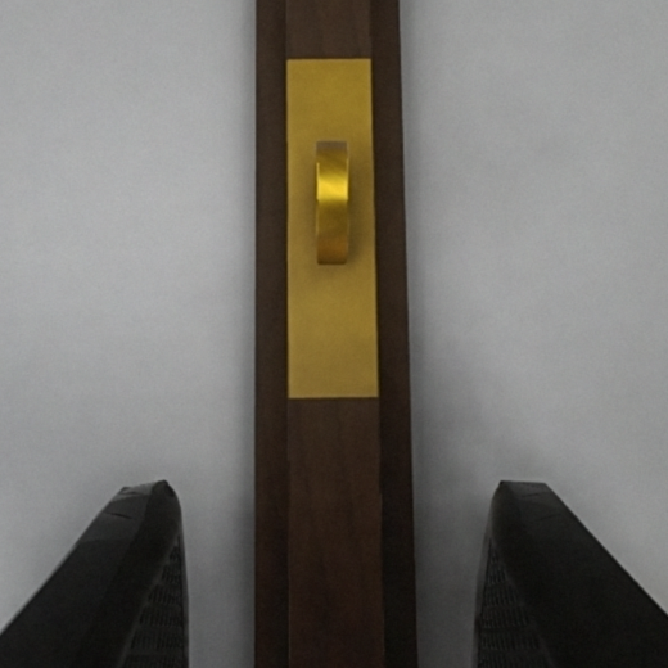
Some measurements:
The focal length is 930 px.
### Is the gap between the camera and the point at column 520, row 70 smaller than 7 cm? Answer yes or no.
No

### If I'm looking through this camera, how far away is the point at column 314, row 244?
The point at column 314, row 244 sits about 12.6 cm away.

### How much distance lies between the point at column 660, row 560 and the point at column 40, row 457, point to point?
Roughly 9.0 cm.

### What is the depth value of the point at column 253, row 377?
Close to 13.7 cm.

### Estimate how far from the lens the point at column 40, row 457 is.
Approximately 13.5 cm.

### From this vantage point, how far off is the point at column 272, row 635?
About 12.6 cm from the camera.

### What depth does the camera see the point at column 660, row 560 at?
Looks like 13.4 cm.

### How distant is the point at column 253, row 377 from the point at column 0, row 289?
I get 4.0 cm.

